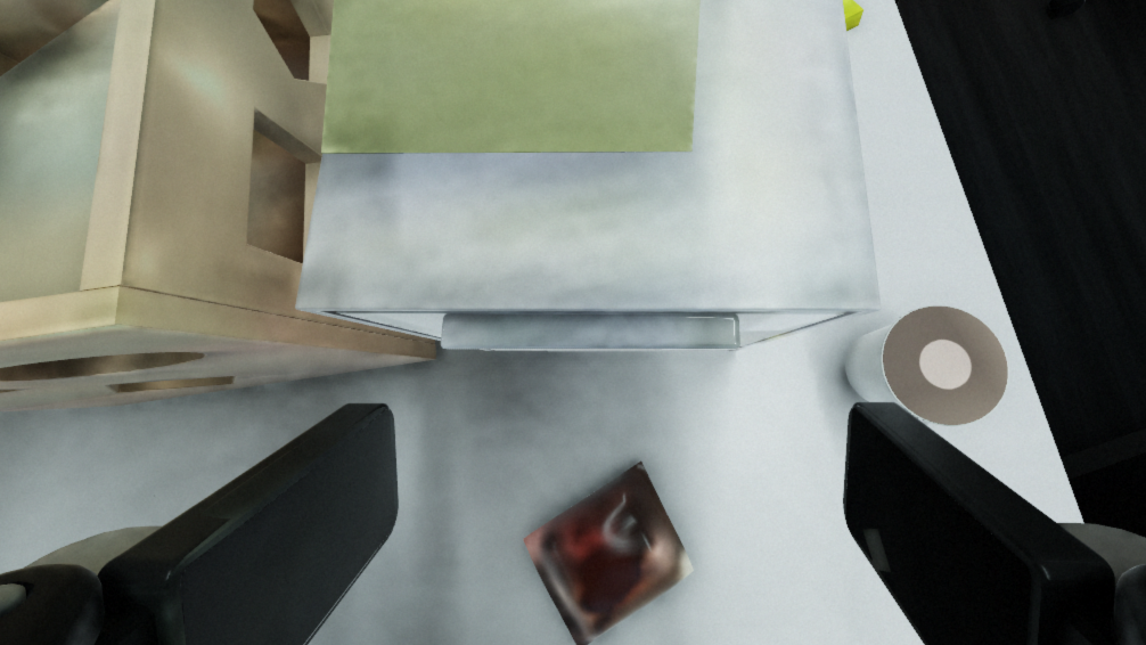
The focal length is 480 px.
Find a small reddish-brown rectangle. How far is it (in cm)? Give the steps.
Location: (622, 554)
Edge pixels: (550, 594), (668, 517)
Apparent size = sqrt((668 - 550)^2 + (594 - 517)^2) = 141 px
Actual size: about 5.5 cm
Depth = focal length * actual size / apparent size = 480 * 5.5 / 141 = 18.7 cm
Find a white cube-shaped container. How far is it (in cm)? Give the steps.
Location: (488, 164)
Edge pixels: (327, 87), (854, 91)
Apparent size = sqrt((854 - 327)^2 + (91 - 87)^2) = 527 px
Actual size: about 11.4 cm
Depth = focal length * actual size / apparent size = 480 * 11.4 / 527 = 10.4 cm
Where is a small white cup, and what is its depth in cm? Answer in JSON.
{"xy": [951, 365], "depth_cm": 17.4}
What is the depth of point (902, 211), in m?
0.237
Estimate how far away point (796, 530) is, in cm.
20.1
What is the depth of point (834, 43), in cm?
10.7
